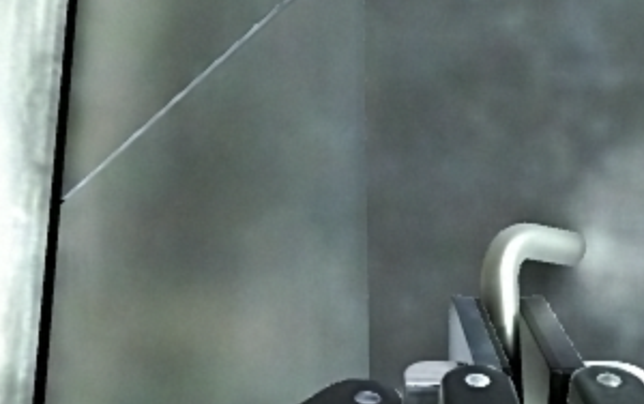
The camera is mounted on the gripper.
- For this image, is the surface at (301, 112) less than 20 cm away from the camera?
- no
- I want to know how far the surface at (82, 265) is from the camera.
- 69.2 cm
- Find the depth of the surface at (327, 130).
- 37.4 cm
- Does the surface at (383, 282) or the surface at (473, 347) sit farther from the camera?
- the surface at (383, 282)
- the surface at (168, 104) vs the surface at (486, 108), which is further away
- the surface at (168, 104)
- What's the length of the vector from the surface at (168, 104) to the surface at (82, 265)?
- 20.9 cm
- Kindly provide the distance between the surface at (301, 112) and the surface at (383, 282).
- 18.2 cm
